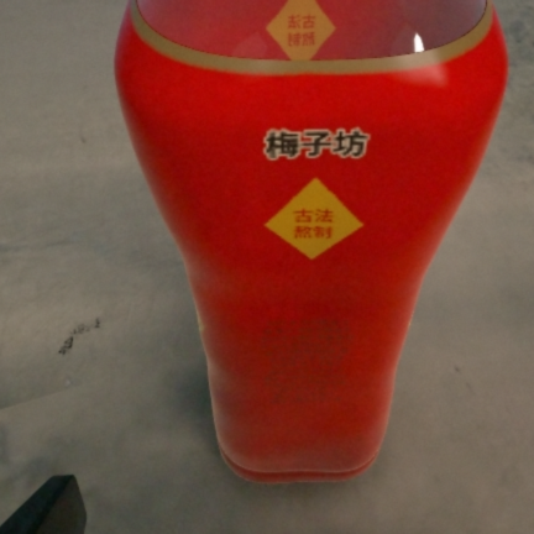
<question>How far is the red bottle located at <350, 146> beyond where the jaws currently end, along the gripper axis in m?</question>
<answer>0.008 m</answer>
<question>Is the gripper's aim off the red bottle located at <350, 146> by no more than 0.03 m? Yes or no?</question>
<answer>No</answer>
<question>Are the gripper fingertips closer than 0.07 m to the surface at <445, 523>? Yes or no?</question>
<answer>No</answer>
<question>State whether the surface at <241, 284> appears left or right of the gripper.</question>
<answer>Left</answer>
